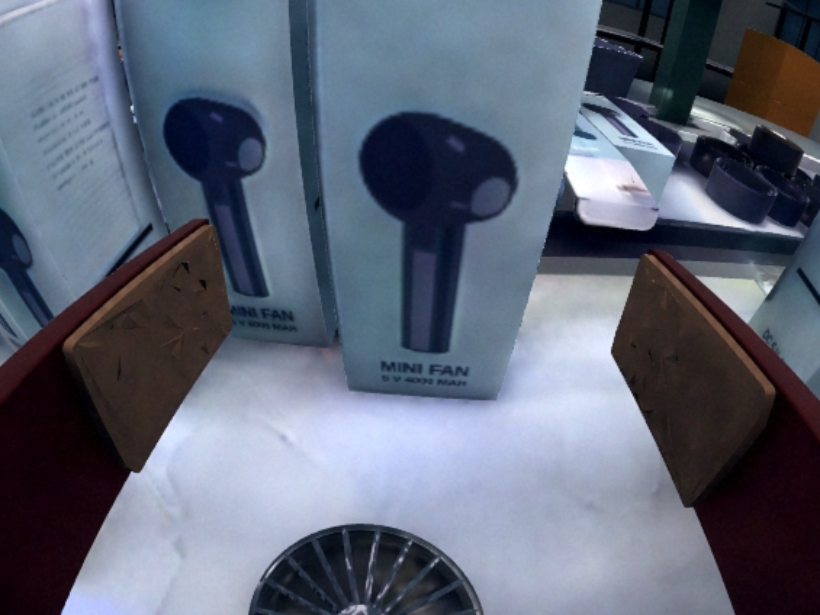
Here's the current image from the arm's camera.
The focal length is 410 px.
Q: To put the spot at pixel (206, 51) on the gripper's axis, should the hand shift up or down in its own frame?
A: In the gripper's own frame, pointing straight at the spot at pixel (206, 51) requires the gripper to move up.
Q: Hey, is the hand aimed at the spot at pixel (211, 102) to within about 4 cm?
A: no
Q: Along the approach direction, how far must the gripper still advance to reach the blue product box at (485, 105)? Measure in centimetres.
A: The blue product box at (485, 105): 4.4 cm.
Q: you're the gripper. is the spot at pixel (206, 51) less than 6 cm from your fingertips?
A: no
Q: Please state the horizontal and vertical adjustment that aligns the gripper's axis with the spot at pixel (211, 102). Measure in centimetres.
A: The alignment correction needed for the spot at pixel (211, 102) in the tool frame is 7.6 cm to the left and 3.8 cm up.
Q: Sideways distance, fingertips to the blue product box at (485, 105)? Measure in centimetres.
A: 1.4 cm to the right to line up with the blue product box at (485, 105).
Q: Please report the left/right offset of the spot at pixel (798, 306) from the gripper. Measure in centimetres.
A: Roughly 19.1 cm to the right.
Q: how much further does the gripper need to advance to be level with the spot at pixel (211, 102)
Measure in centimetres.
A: The spot at pixel (211, 102) is 7.0 cm ahead.
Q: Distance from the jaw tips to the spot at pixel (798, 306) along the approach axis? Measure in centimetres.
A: 7.6 cm ahead.
